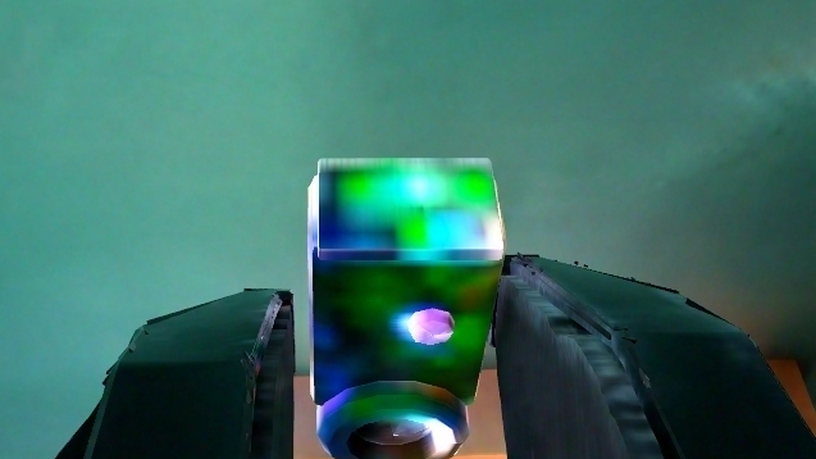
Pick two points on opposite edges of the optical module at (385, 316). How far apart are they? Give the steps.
Actual size: about 1.3 cm
Edges: (308, 316), (492, 316)
Apparent size = 492 - 308 = 184 px
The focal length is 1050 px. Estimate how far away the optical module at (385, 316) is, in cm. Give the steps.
Distance = focal length * actual size / apparent size = 1050 * 1.3 / 184 = 7.4 cm
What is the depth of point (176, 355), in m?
0.050
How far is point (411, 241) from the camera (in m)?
0.066
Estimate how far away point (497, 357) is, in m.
0.076
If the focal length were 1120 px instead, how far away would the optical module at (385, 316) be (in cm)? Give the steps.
Distance = focal length * actual size / apparent size = 1120 * 1.3 / 184 = 7.9 cm
